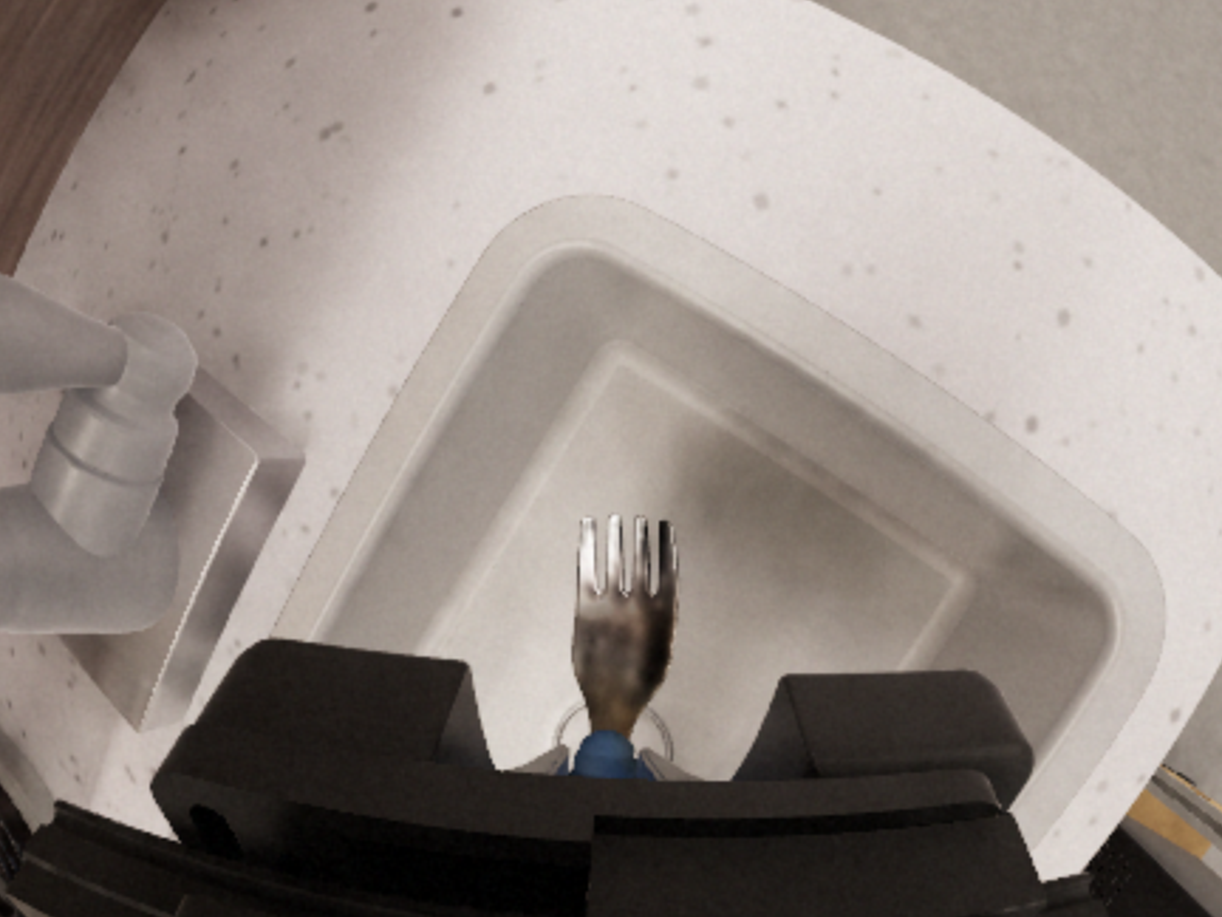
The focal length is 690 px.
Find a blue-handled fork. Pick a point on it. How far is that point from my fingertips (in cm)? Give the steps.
Where the fingertips would meet: at (599, 760), depth ≈ 15.2 cm
Blue-handled fork: at (640, 649), depth ≈ 15.6 cm
Forward = object depth - fingertip depth = 15.6 - 15.2 = 0.4 cm
Right of the fingertips ≈ 0.9 cm
Down from the fingertips ≈ -2.7 cm
Straight-line distance = sqrt(forward^2 + right^2 + down^2) = sqrt(0.4^2 + 0.9^2 + (-2.7)^2) = 2.9 cm
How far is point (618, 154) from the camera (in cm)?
14.5
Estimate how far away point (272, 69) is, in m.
0.169
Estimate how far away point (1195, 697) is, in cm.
11.0
